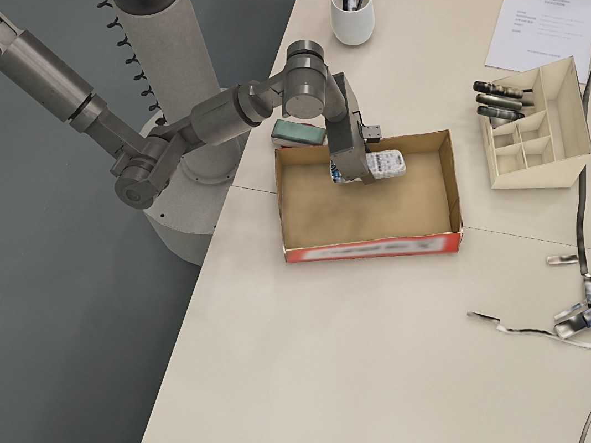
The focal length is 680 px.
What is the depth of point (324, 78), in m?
1.008
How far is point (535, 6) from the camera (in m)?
1.523
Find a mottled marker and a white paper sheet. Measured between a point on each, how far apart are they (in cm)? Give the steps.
Mottled marker: pixel (488, 87), depth: about 134.2 cm
White paper sheet: pixel (544, 8), depth: about 152.1 cm
Offset across the image: about 28.3 cm
Depth offset = 152.1 - 134.2 = 17.9 cm
Distance = sqrt(offset across the image^2 + depth offset^2) = sqrt(28.3^2 + 17.9^2) = 33.5 cm
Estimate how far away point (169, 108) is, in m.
1.669
